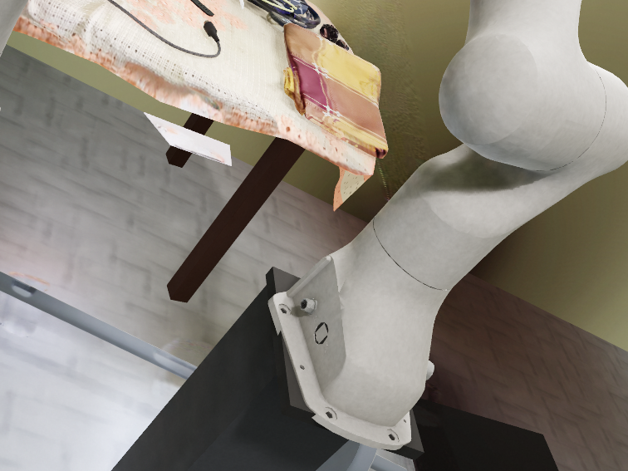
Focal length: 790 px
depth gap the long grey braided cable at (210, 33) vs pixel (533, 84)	66.9 cm.
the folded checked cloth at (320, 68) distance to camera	144.0 cm.
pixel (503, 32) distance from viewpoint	66.8 cm.
